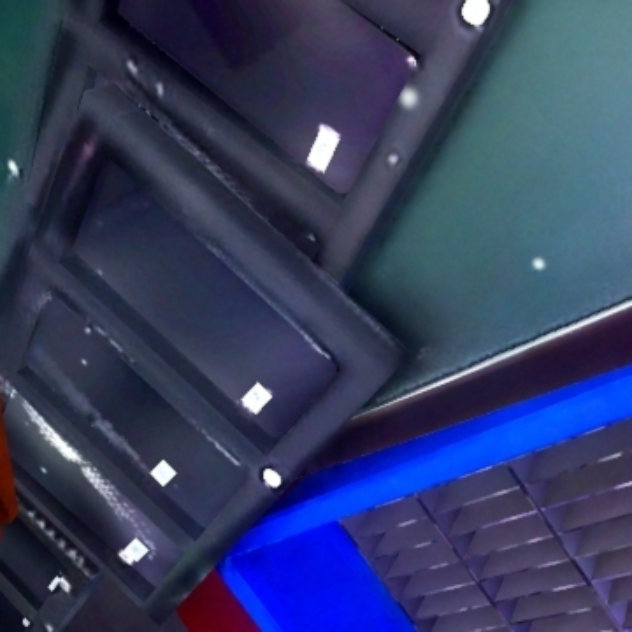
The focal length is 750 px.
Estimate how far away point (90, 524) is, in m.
0.556
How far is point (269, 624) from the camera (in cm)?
58.2
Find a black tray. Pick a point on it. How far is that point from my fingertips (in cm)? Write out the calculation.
Where the fingertips would meet: at (365, 436), depth ≈ 7.3 cm
Black tray: at (355, 339), depth ≈ 35.8 cm
Forward = object depth − fingertip depth = 35.8 − 7.3 = 28.5 cm
Right of the fingertips ≈ -0.2 cm
Down from the fingertips ≈ 0.0 cm
Straight-line distance = √(forward² + right² + down²) = √(28.5² + (-0.2)² + 0.0²) = 28.5 cm
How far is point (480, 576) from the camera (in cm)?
61.9
